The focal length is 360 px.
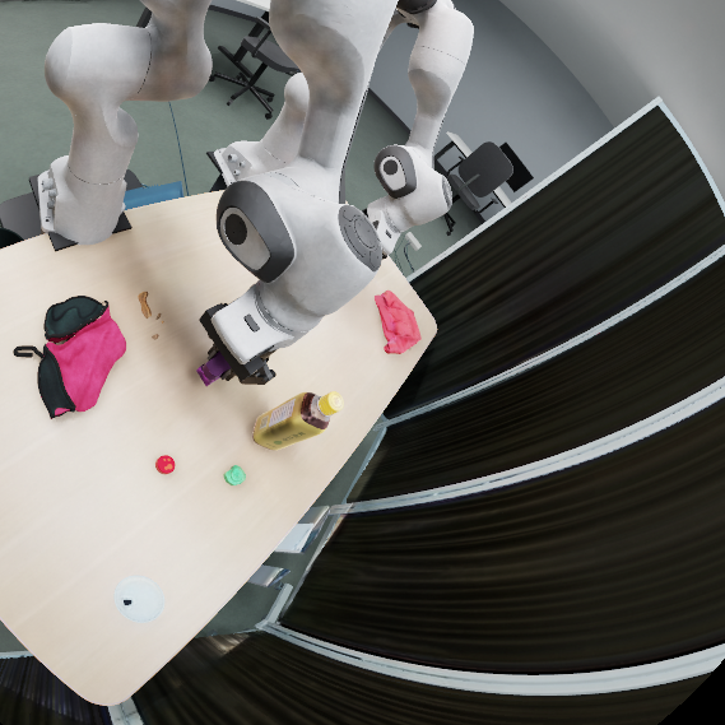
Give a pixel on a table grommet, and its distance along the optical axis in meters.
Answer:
[136,590], 0.361 meters

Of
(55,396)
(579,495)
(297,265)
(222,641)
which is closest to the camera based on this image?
(297,265)

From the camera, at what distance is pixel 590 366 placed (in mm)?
927

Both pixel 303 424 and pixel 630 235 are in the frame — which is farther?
pixel 630 235

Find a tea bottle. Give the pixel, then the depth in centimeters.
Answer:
(284, 418), 52.6 centimeters

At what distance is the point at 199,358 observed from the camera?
586mm

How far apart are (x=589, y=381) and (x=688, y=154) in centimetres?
77.8

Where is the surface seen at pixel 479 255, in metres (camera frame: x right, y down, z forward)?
(0.404, -0.354, 1.132)

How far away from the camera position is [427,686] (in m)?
0.45

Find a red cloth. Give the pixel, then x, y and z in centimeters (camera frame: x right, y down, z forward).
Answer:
[393, 321], at (8.8, -11.6, 101.6)

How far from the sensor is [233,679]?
49.5 cm

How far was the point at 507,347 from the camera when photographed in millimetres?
1206

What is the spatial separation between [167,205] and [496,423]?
3.579 feet

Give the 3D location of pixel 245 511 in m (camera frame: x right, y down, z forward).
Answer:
(-0.188, 0.252, 0.538)

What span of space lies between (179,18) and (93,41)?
0.347 feet

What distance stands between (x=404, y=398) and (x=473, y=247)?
697 mm

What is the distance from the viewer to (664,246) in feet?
2.59

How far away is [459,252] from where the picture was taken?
117.1cm

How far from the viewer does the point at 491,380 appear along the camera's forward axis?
1.28 meters

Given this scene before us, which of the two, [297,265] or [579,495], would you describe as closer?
[297,265]
